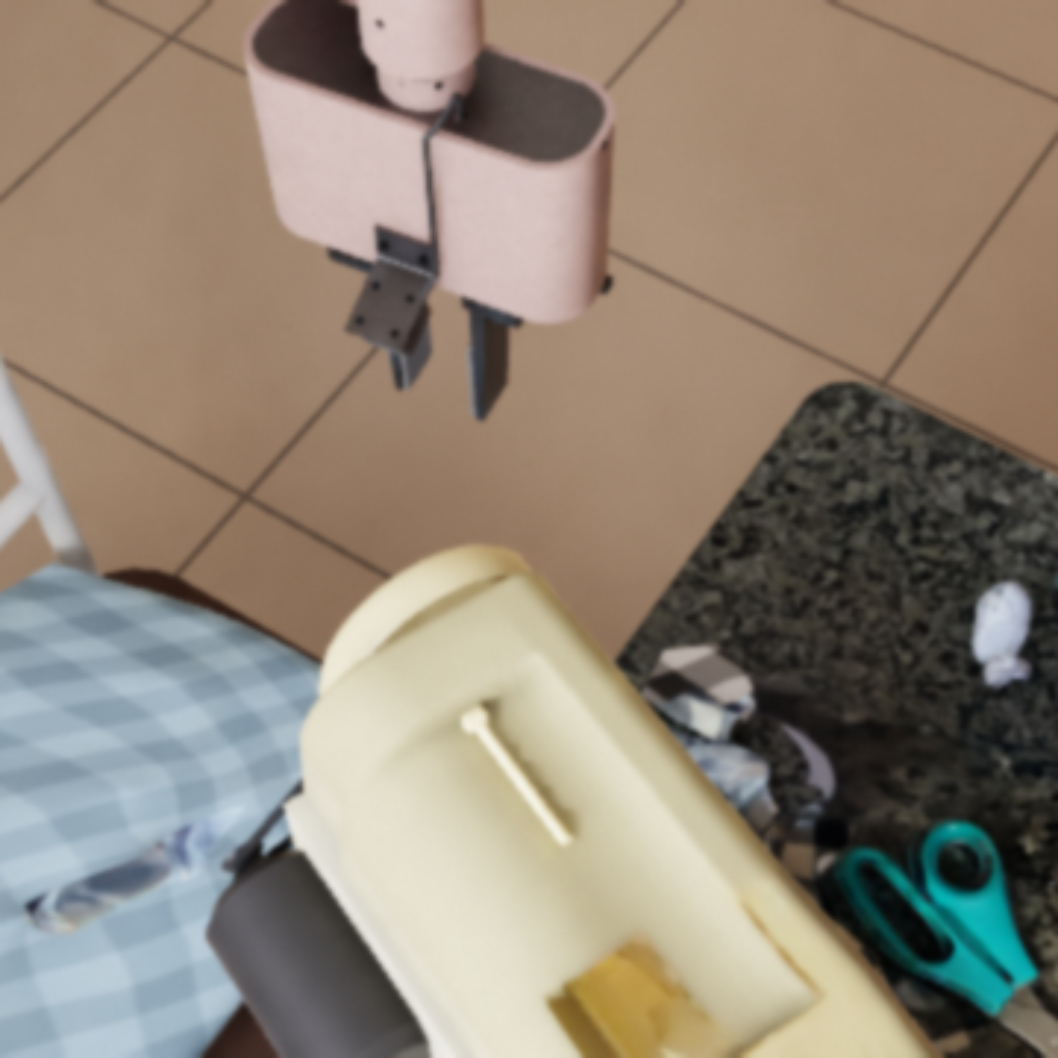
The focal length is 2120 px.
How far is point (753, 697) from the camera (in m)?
1.035
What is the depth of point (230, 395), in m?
2.102
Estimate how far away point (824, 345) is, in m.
2.140
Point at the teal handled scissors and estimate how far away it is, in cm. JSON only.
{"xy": [991, 933], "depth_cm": 95.5}
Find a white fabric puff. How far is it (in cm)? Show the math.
Pixel: (994, 615)
Endpoints: (1002, 581), (1002, 684)
Apparent size = 684 - 581 = 103 px
Actual size ≈ 5.2 cm
Distance from the camera = focal length * actual size / apparent size = 2120 * 5.2 / 103 = 107.0 cm
